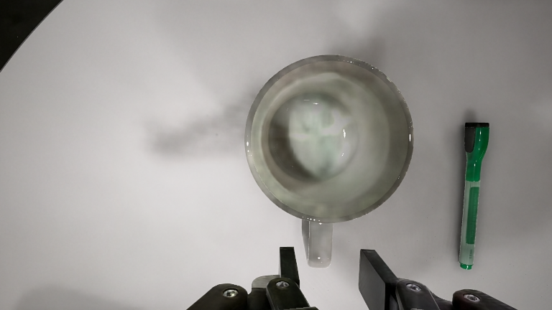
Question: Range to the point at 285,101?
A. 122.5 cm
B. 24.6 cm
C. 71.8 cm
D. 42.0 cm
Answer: B.

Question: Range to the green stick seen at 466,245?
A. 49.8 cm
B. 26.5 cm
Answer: B.

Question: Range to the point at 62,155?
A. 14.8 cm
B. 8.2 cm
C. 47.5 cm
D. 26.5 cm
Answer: D.

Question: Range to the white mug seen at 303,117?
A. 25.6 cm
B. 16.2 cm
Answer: A.

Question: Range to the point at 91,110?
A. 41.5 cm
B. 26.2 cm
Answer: B.

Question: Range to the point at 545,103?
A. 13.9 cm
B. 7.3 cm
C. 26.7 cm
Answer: C.

